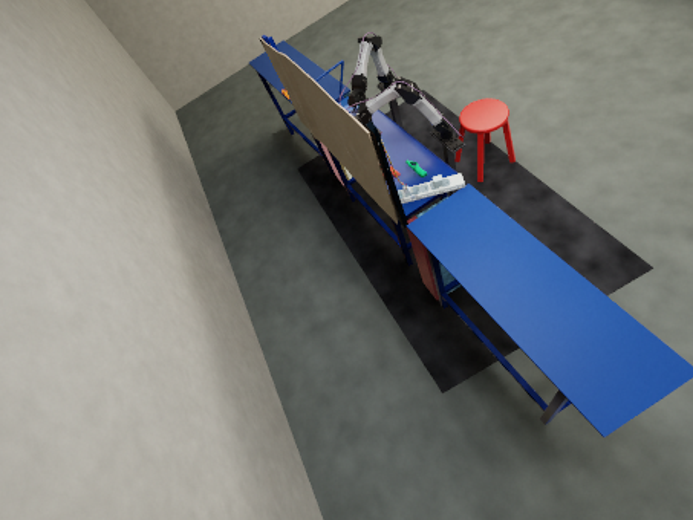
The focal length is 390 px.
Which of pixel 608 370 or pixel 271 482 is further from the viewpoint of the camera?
pixel 271 482

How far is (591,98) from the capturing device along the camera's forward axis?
2963 mm

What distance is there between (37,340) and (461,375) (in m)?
2.008

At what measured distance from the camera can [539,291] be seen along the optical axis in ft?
5.420

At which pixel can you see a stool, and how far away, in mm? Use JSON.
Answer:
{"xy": [485, 117], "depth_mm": 2573}

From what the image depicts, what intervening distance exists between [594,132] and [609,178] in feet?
1.356

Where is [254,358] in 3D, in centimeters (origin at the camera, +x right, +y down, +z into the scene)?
(-59.9, 63.5, 250.4)

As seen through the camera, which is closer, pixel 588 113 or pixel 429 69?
pixel 588 113

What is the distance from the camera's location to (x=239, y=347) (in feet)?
7.730

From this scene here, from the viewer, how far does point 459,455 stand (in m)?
2.114

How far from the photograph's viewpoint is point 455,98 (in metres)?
3.371

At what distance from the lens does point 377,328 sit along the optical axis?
2572mm

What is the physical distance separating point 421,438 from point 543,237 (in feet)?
4.682

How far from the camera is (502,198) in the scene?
276.8 cm

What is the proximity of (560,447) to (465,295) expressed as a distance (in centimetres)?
89.2

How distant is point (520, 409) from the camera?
2139 millimetres

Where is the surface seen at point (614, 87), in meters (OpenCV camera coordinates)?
(1.934, -1.256, 2.951)
